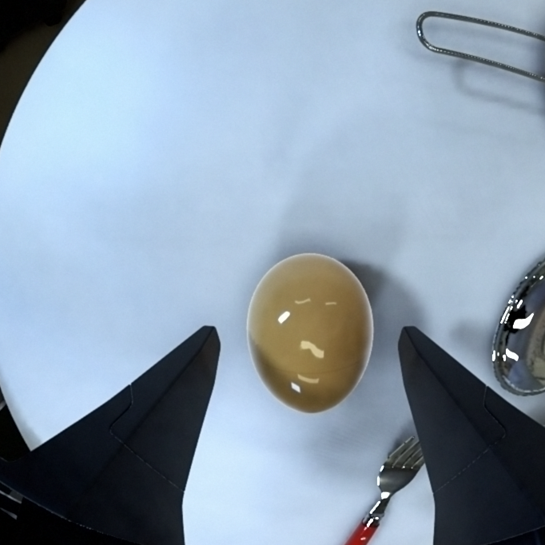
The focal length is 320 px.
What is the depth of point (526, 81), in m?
0.112
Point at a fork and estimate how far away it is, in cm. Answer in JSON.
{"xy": [364, 531], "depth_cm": 17.3}
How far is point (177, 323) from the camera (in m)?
0.139
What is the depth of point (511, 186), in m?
0.124
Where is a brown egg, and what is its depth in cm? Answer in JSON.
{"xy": [298, 329], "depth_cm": 9.2}
